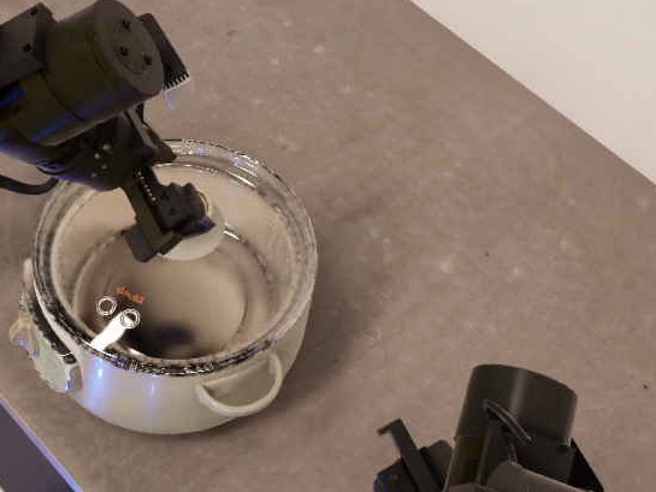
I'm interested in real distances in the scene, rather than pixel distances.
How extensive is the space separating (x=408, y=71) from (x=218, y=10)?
0.275 meters

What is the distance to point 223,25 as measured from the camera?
1.069m

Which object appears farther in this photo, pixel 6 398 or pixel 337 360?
pixel 337 360

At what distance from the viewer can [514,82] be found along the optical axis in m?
1.116

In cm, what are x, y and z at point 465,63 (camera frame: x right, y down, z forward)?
(19.7, -26.2, 112.0)

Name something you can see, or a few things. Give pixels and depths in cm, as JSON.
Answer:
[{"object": "pale green pot", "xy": [153, 397], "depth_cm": 66.1}]

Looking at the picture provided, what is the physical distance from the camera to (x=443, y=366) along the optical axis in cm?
83.8

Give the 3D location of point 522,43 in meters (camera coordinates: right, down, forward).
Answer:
(0.273, -0.282, 1.084)

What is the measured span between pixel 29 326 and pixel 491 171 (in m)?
0.585

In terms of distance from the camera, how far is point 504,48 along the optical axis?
1.110m

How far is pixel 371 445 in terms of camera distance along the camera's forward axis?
2.547 feet

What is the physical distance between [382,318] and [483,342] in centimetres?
11.3

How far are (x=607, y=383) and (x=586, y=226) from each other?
8.35 inches

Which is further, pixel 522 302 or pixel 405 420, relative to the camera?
pixel 522 302

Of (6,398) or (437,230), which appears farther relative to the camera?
(437,230)

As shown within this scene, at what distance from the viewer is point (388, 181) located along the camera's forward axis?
96.7 centimetres

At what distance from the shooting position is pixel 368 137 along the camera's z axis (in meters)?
1.002

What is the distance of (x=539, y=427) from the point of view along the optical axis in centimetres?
42.4
